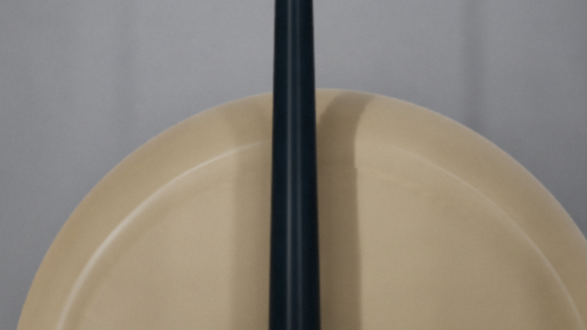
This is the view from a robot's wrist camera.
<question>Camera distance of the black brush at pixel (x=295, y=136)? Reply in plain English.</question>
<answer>In this image, the depth of the black brush at pixel (x=295, y=136) is roughly 8.7cm.</answer>
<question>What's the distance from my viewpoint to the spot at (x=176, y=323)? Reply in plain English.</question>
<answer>The spot at (x=176, y=323) has a depth from the camera of 10.4cm.</answer>
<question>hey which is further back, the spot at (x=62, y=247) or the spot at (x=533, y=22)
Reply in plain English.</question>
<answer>Out of the spot at (x=62, y=247) and the spot at (x=533, y=22), the one further from the camera is the spot at (x=533, y=22).</answer>
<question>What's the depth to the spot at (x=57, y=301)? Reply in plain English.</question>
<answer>Measured from the camera, the spot at (x=57, y=301) is 10.4cm away.</answer>
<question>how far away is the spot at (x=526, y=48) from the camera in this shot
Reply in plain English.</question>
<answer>The picture puts the spot at (x=526, y=48) at a depth of 19.7cm.</answer>
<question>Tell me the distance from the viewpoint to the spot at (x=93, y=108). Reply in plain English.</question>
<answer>Along the camera's viewing axis, the spot at (x=93, y=108) is 20.4cm out.</answer>
